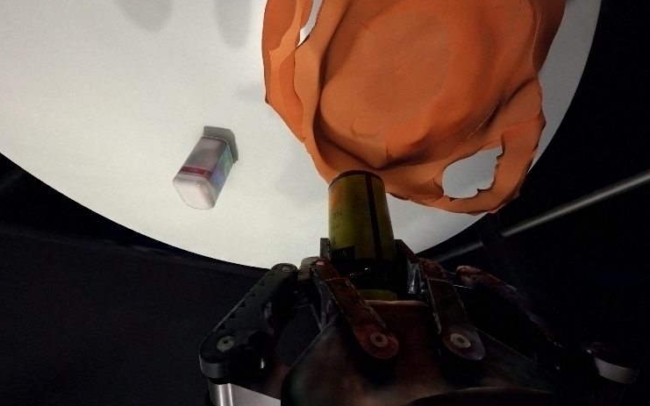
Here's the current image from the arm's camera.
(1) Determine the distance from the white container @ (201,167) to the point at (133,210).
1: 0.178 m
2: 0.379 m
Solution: 2
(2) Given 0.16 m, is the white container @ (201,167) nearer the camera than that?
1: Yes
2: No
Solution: 2
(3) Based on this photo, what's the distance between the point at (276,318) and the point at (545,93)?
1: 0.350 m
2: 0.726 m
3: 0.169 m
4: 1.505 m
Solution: 1
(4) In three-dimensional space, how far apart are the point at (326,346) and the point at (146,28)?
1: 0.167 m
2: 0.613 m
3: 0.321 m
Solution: 3
